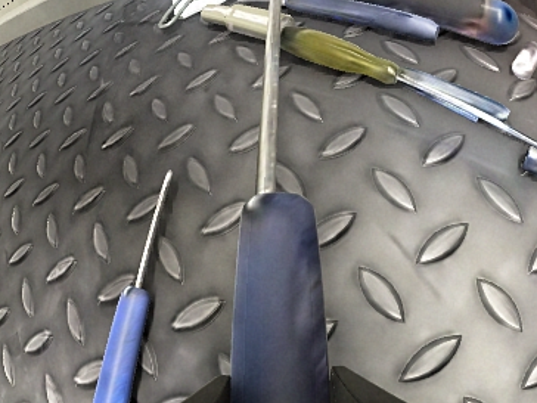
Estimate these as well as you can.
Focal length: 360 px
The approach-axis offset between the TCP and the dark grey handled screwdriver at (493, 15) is 10.1 centimeters.
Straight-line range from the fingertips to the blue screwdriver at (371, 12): 20.4 centimeters.
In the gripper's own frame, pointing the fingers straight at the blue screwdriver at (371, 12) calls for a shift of 5.6 centimeters to the right and 13.7 centimeters up.
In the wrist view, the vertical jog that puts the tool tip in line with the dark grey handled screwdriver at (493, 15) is 13.1 centimeters up.
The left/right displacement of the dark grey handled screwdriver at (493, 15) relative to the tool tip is 11.9 centimeters to the right.
